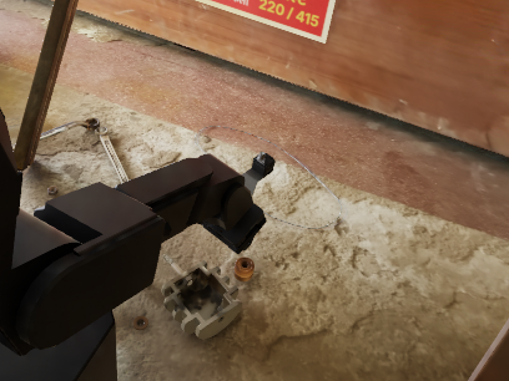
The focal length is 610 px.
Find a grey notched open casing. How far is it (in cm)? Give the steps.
Location: (218, 301)
Endpoints: (175, 321), (229, 277)
Span in the image = √((229 - 175)² + (321 - 277)²) = 70 px
Physical span ≈ 10.4 cm
Distance = focal length × physical span / span in the image = 610 × 10.4 / 70 = 90.6 cm
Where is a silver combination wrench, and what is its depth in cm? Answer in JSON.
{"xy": [106, 142], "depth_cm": 122.8}
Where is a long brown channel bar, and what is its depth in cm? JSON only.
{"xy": [60, 21], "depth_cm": 105.9}
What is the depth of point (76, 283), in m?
0.517
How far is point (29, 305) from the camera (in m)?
0.484
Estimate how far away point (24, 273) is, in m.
0.485
